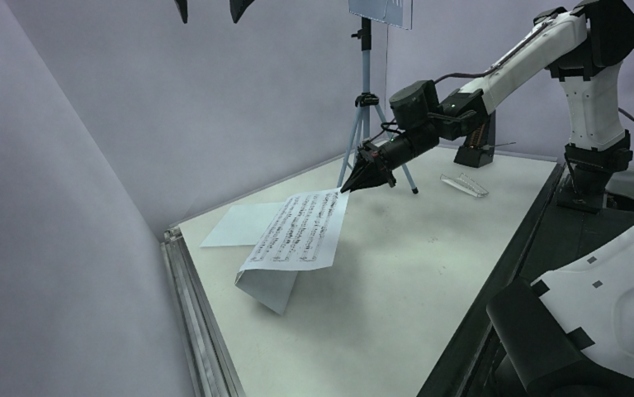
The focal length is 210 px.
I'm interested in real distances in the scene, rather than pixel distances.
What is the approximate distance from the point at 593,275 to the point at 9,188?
1.405 ft

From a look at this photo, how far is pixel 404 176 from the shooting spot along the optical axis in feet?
2.533

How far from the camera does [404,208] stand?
1.941ft

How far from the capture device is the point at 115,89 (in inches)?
20.15

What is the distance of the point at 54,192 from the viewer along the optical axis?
214mm

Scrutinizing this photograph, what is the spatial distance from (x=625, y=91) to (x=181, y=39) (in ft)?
4.237

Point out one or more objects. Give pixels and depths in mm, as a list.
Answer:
- light blue music stand (367, 14): 391 mm
- sheet music page (276, 285): 385 mm
- clear metronome cover (484, 193): 603 mm

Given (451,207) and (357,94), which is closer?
(451,207)

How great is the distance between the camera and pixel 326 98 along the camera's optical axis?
92.7cm

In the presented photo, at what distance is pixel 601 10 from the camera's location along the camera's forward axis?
30.9 cm

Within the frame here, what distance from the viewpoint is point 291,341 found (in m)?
0.319

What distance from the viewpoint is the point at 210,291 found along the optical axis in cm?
42.0

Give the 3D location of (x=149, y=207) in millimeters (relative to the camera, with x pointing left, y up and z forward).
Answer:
(510, -26, 629)

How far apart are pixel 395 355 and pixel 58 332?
0.343 metres

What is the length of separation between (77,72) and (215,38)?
1.109ft

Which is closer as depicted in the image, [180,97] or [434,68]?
[180,97]

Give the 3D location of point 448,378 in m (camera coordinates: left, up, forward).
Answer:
(-0.171, -0.234, 0.269)

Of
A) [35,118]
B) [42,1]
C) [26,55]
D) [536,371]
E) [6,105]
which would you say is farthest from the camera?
[42,1]
